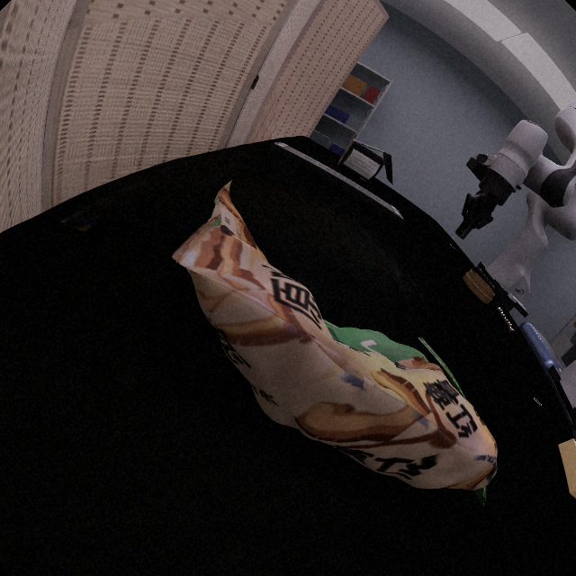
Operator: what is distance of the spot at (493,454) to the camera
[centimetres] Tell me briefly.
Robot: Somewhere near 7.0 cm.
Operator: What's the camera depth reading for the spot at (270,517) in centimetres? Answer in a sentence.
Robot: That's 6.6 cm.
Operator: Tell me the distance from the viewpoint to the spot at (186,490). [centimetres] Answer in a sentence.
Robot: It's 6.3 cm away.
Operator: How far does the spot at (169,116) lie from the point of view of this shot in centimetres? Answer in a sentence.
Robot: The spot at (169,116) sits about 53.3 cm away.
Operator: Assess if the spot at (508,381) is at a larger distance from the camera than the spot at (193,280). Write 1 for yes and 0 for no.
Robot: 1
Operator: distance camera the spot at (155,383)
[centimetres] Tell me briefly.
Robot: 8.4 cm or so.
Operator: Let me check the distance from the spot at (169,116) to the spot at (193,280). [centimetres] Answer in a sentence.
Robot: I get 67.3 cm.
